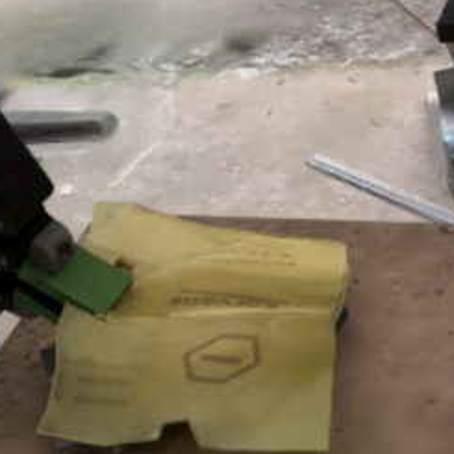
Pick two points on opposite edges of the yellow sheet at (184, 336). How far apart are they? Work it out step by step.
Physical size ≈ 10.8 cm
Edge pixels: (61, 314), (333, 363)
Size in the image = √((333 - 61)² + (363 - 314)²) = 276 px
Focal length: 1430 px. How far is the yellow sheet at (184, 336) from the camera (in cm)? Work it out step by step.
Depth = focal length × physical size / size in the image = 1430 × 10.8 / 276 = 56.0 cm
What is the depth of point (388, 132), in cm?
225.0
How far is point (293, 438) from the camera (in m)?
0.517
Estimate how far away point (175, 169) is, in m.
2.240
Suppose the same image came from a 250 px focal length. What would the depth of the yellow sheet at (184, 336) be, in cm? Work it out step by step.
Depth = focal length × physical size / size in the image = 250 × 10.8 / 276 = 9.8 cm
